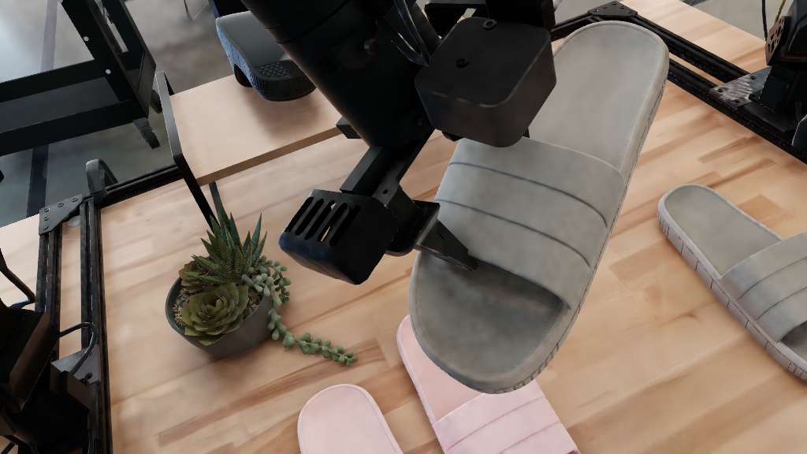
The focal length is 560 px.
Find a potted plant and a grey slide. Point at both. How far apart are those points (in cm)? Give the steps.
Potted plant: pixel (195, 303), depth ≈ 56.5 cm
Grey slide: pixel (767, 278), depth ≈ 51.1 cm
Gap across the image ≈ 54.3 cm
Depth gap = 56.5 - 51.1 = 5.4 cm
Straight-line distance = sqrt(gap across the image^2 + depth gap^2) = sqrt(54.3^2 + 5.4^2) = 54.6 cm
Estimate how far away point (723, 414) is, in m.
0.490
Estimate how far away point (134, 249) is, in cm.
74.8
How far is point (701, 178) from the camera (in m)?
0.690
